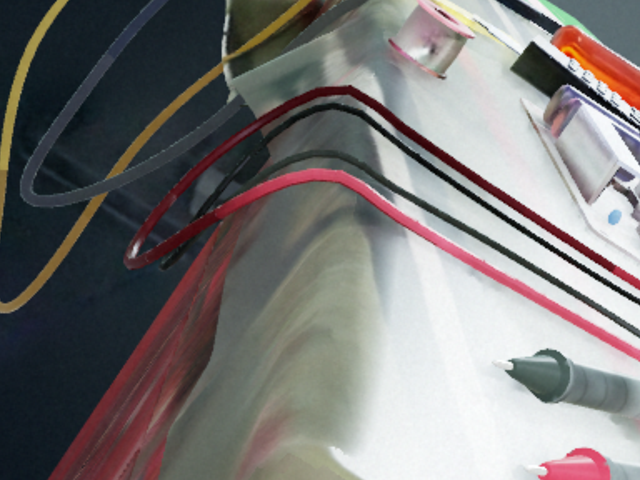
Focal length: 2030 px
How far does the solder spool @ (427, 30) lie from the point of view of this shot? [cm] 83.1
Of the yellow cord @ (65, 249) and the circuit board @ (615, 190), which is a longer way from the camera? yellow cord
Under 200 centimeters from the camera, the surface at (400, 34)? Yes.
